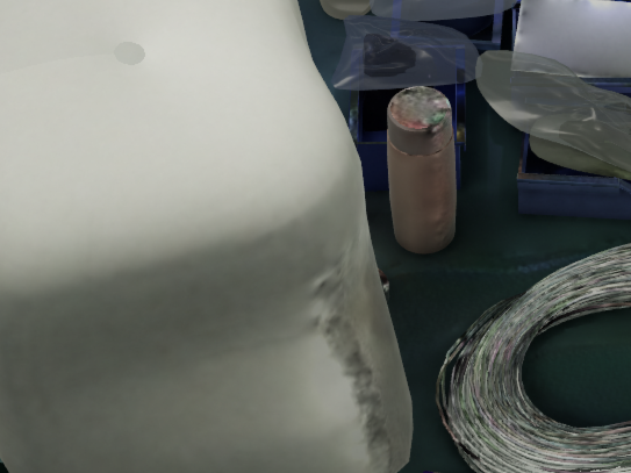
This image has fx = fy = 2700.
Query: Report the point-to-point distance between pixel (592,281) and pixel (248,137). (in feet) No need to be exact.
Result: I'd say 2 feet.
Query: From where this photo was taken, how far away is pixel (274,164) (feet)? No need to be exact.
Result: That's 8 feet.
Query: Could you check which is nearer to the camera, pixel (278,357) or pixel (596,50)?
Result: Pixel (278,357) is nearer.
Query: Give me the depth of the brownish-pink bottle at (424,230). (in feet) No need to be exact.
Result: I'd estimate 9 feet.
